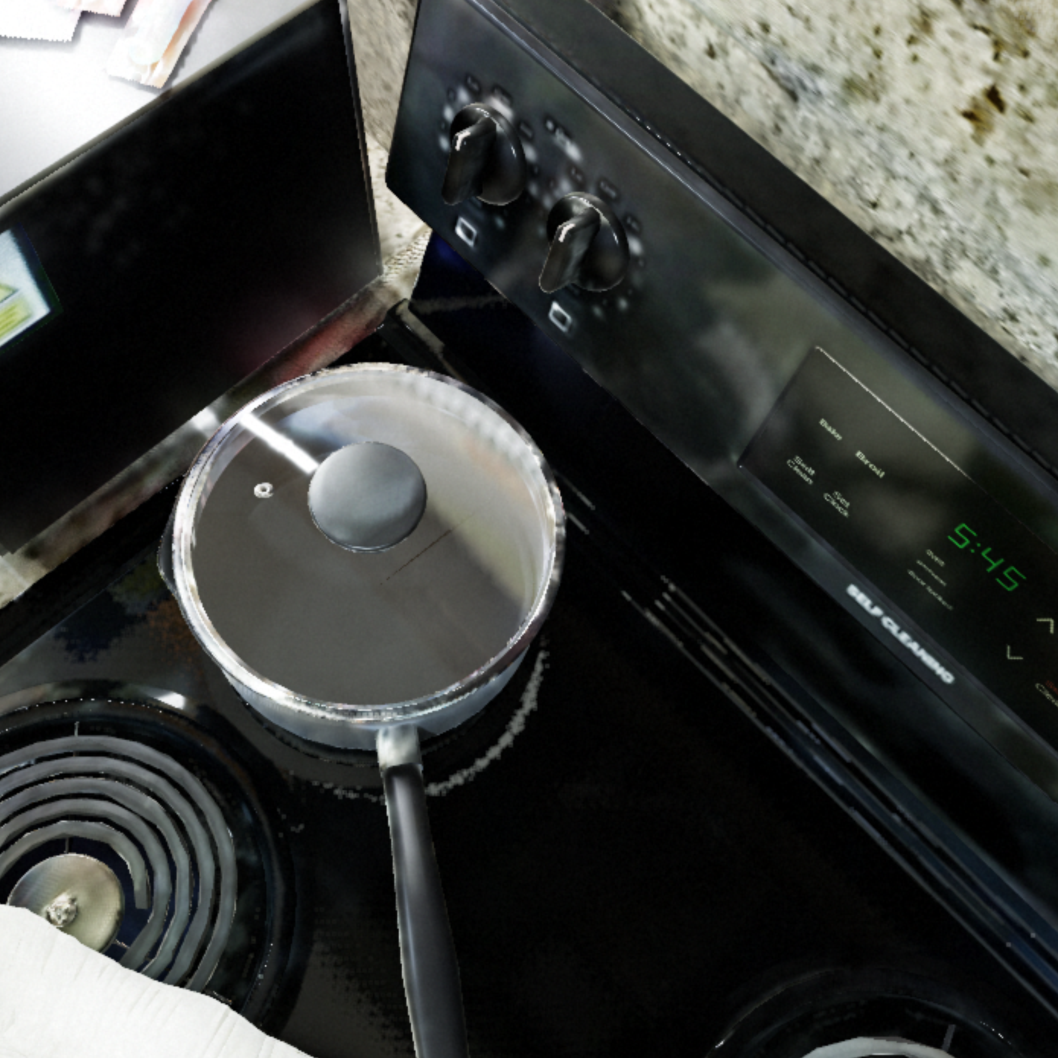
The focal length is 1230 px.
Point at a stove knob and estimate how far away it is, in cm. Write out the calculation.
Pixel: (588, 264)
Endpoints: (584, 193), (584, 288)
Size in pixels = 288 − 193 = 95 px
Physical size ≈ 4.7 cm
Distance = focal length × physical size / size in pixels = 1230 × 4.7 / 95 = 60.9 cm
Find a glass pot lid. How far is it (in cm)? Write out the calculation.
Pixel: (355, 568)
Endpoints: (172, 541), (565, 541)
Size in pixels = 565 − 172 = 393 px
Physical size ≈ 20.6 cm
Distance = focal length × physical size / size in pixels = 1230 × 20.6 / 393 = 64.5 cm
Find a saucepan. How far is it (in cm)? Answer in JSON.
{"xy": [437, 1019], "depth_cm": 56.3}
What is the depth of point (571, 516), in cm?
77.2
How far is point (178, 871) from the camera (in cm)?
66.5
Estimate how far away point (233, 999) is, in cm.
66.4
